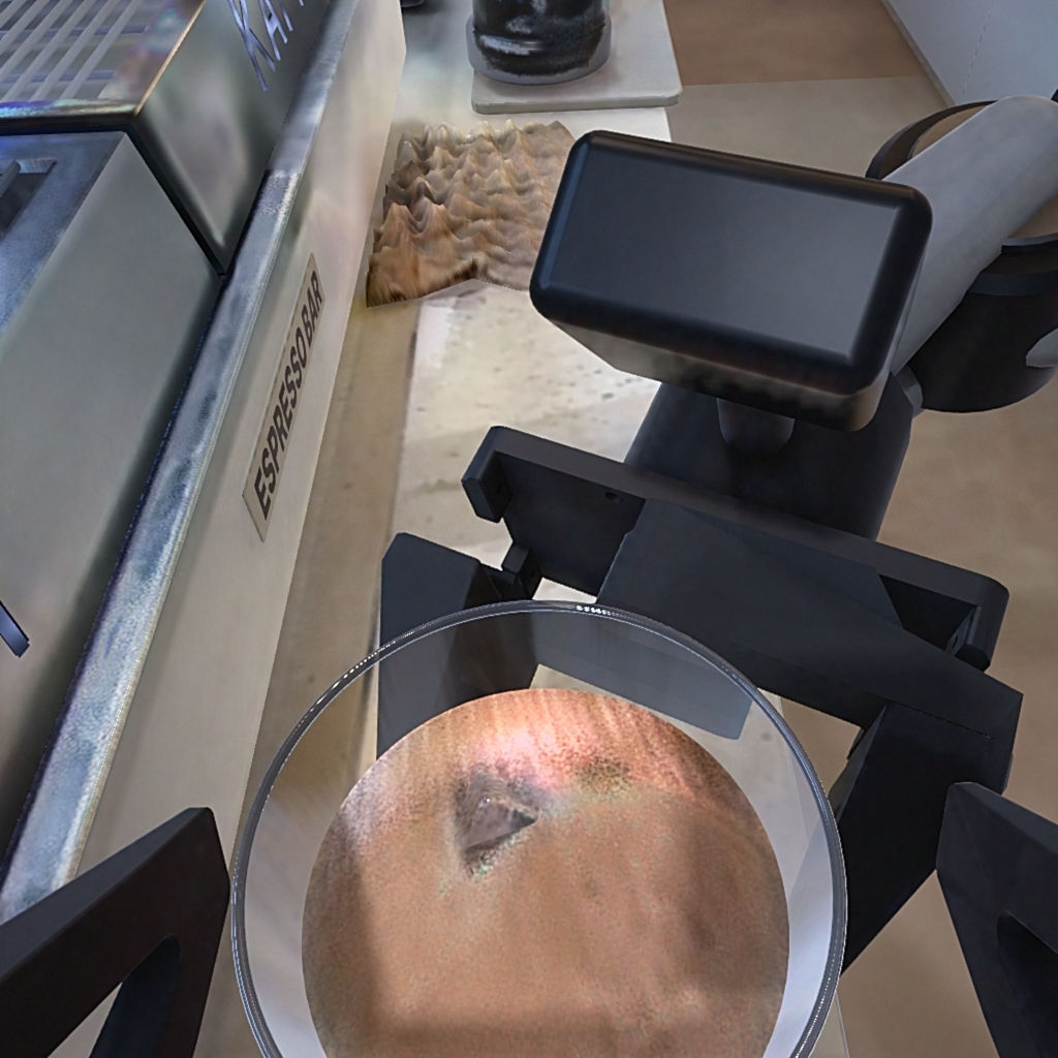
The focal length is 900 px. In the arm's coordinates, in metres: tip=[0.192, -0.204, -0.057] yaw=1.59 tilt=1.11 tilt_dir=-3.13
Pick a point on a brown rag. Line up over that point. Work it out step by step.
Brown rag: pixel (427, 241)
Going straight down, the gripper lands at: (577, 901)
Error right in the picture ≈ -0.060 m
Error up in the picture ≈ 0.365 m
Picture right, in the arm's axes = (cos(yaw), sin(yaw)) = (cos(1.59), sin(1.59)) = (-0.019, 1.000)
Picture up, in the arm's axes = (-sin(yaw), cos(yaw)) = (-1.000, -0.019)
Move = error right × picture right + error up × picture up = -0.060 × (-0.019, 1.000) + 0.365 × (-1.000, -0.019) = (-0.364, -0.067) m
Target = tip + move = (0.192, -0.204) + (-0.364, -0.067) = (-0.172, -0.271) m
Length of the move = √((-0.364)² + (-0.067)²) = 0.370 m
Lined up before the move (within 0.02 m)? 0.370 ≥ 0.02, so no
